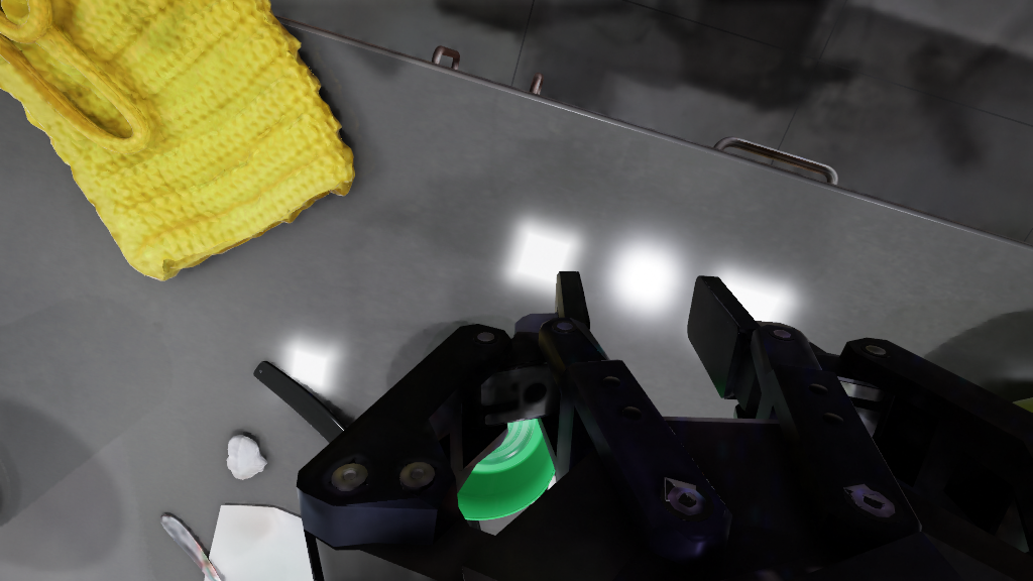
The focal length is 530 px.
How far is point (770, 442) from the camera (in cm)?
9.3
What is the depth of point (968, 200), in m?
1.183
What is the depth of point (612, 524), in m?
0.075
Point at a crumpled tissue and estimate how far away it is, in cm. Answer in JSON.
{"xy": [240, 448], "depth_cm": 42.0}
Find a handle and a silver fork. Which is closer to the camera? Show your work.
Handle: at (832, 177), depth ≈ 41.7 cm
Silver fork: at (195, 547), depth ≈ 47.4 cm
Compare the depths: 41.7 < 47.4
Closer to the camera: handle
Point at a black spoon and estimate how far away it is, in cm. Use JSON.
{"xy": [273, 378], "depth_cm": 40.3}
